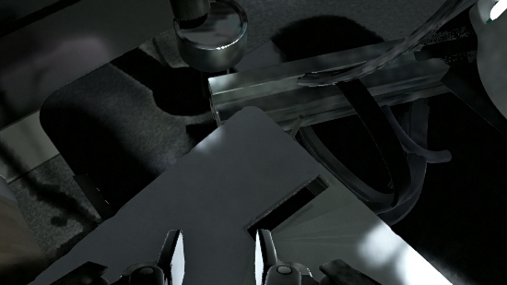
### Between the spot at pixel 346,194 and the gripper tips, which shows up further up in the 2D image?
the spot at pixel 346,194

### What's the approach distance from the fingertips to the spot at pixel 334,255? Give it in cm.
approx. 3 centimetres

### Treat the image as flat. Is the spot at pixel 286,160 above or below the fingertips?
above

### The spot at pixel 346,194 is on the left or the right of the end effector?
right

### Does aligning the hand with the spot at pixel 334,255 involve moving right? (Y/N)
Y

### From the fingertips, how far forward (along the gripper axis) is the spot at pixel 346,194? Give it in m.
approx. 0.05 metres

